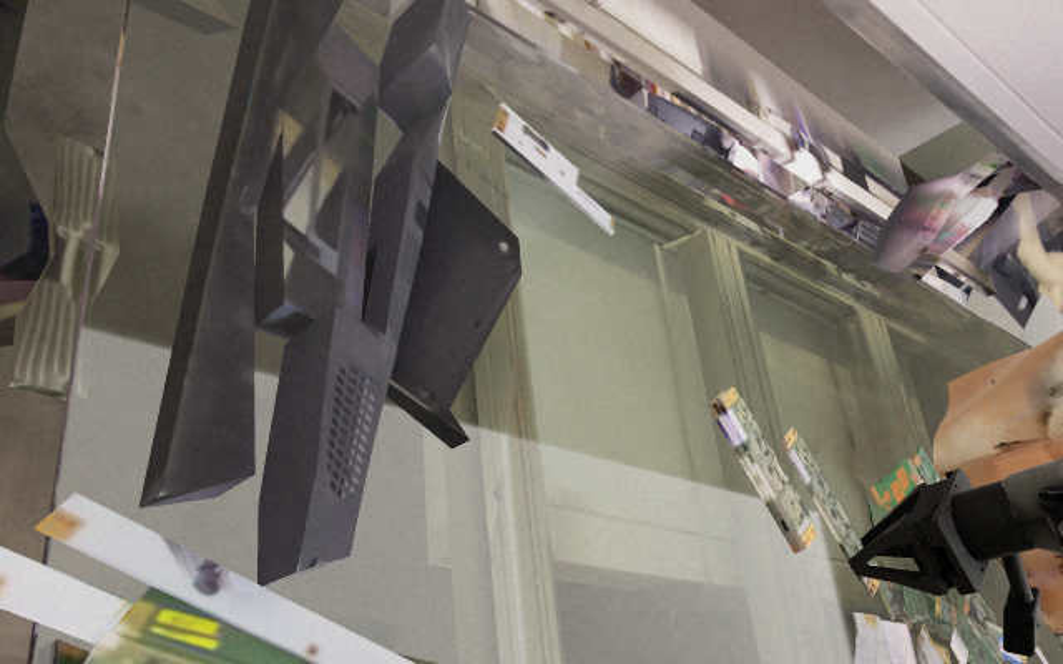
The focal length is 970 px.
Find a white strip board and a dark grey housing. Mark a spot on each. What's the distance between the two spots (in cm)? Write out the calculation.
White strip board: pixel (537, 146), depth ≈ 85.7 cm
Dark grey housing: pixel (347, 336), depth ≈ 55.9 cm
Difference across the image ≈ 20.0 cm
Depth difference = 85.7 - 55.9 = 29.8 cm
Distance = √(difference across the image² + depth difference²) = √(20.0² + 29.8²) = 35.9 cm
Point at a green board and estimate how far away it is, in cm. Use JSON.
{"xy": [813, 487], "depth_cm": 83.7}
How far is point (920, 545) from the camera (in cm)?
76.9
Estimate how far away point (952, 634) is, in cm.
102.5
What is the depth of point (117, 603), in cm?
45.8
